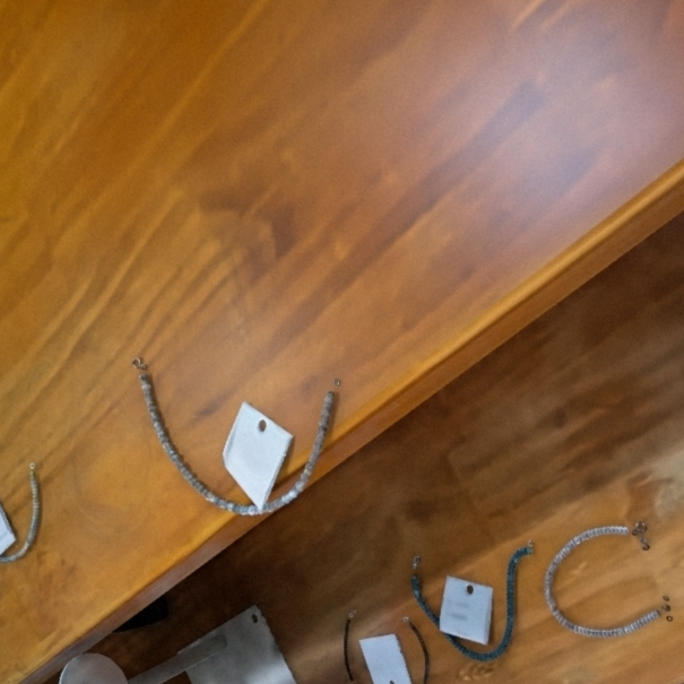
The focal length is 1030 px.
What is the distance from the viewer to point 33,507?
55.0cm

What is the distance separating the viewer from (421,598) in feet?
2.15

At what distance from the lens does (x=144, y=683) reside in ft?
2.29

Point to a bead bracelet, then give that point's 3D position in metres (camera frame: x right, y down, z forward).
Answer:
[581,537], at (0.133, 0.108, 0.587)

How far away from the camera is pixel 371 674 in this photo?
27.11 inches

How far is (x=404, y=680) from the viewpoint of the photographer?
2.210ft

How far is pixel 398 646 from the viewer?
2.213 feet

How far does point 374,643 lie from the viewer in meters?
0.68

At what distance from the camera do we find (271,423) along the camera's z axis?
0.45 m

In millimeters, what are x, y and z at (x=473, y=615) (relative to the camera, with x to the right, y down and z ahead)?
(78, 165, 634)

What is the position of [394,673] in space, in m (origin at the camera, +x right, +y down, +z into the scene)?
(0.033, 0.214, 0.678)
